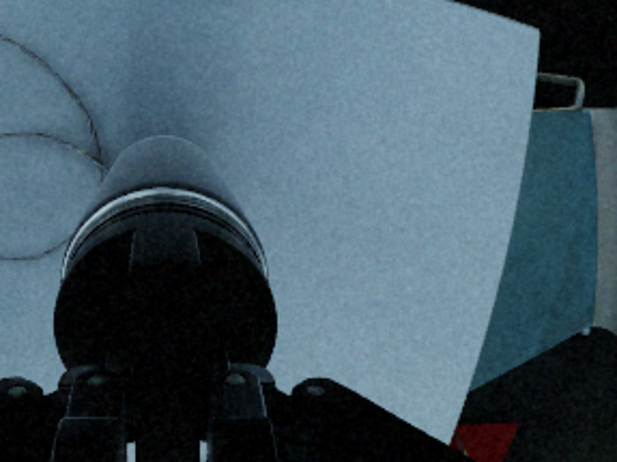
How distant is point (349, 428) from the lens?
0.112 metres

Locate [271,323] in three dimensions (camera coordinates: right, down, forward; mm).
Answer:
(-12, 30, 180)

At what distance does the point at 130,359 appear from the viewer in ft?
0.436

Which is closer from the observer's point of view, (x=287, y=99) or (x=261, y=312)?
(x=261, y=312)

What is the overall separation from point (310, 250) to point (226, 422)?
383 mm

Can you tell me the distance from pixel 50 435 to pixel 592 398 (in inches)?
75.65

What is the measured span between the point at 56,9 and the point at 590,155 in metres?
0.827

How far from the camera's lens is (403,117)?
18.71 inches

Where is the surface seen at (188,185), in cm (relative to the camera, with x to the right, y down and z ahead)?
(-4.6, -1.7, 20.7)

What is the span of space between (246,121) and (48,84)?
0.539ft

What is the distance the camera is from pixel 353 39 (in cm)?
45.0

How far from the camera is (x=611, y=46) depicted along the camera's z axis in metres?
1.370

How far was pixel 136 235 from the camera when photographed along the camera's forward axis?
0.516ft

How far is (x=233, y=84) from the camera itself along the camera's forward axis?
43.4 centimetres

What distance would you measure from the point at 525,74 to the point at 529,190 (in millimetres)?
375

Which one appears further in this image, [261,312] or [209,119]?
[209,119]

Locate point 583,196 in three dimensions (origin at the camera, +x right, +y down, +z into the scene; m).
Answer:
(0.480, -0.063, 0.879)

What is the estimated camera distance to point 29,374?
44.5 centimetres

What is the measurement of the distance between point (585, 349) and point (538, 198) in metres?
0.986

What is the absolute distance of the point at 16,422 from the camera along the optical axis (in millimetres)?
100
